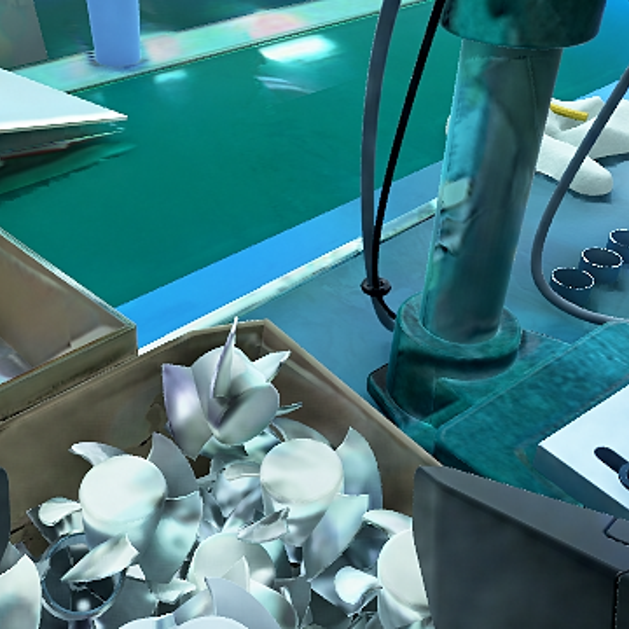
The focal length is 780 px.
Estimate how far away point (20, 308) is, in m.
0.342
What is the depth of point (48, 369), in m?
0.251
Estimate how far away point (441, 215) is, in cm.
29.3
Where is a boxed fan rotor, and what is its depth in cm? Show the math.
Location: (327, 479)
Edges: (265, 456), (355, 536)
Size in the image = sqrt((355 - 265)^2 + (536 - 456)^2) = 120 px
Real size ≈ 3.4 cm
Distance from the camera = focal length * real size / size in the image = 780 * 3.4 / 120 = 22.1 cm
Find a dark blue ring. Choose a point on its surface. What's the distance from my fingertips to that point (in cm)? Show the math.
Where the fingertips would meet: pixel (212, 507), depth ≈ 10.8 cm
Dark blue ring: pixel (607, 259), depth ≈ 44.6 cm
Ahead = object depth - fingertip depth = 44.6 - 10.8 = 33.8 cm
Right of the fingertips ≈ 20.3 cm
Down from the fingertips ≈ -5.8 cm
Straight-line distance = sqrt(ahead^2 + right^2 + down^2) = sqrt(33.8^2 + 20.3^2 + (-5.8)^2) = 39.9 cm
